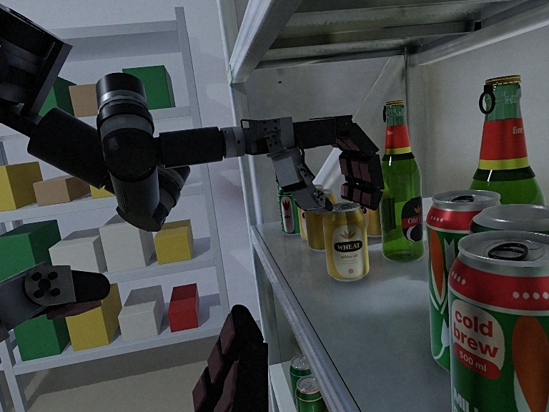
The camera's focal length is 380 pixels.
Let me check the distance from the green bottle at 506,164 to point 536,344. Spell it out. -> Two hundred sixteen millimetres.
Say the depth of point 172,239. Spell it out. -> Two thousand one hundred forty-one millimetres.
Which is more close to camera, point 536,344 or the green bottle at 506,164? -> Point 536,344.
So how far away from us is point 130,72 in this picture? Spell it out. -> One thousand nine hundred fifty-seven millimetres.
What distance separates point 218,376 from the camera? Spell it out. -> Two hundred eighty-eight millimetres.
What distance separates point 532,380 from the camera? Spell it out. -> One hundred eighty-nine millimetres.
